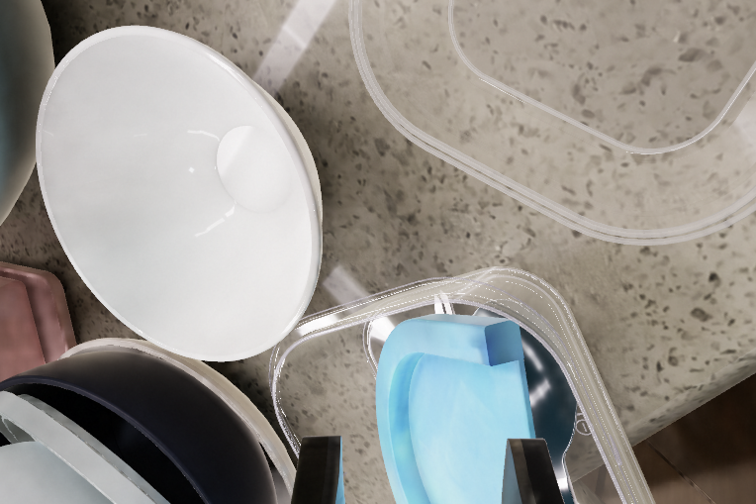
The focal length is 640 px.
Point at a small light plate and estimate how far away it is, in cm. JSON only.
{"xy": [72, 444], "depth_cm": 25.2}
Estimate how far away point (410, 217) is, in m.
0.268
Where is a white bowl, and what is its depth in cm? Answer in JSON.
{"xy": [165, 167], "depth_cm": 28.5}
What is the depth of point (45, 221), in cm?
36.2
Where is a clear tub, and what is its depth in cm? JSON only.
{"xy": [595, 69], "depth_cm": 21.7}
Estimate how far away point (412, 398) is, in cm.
28.1
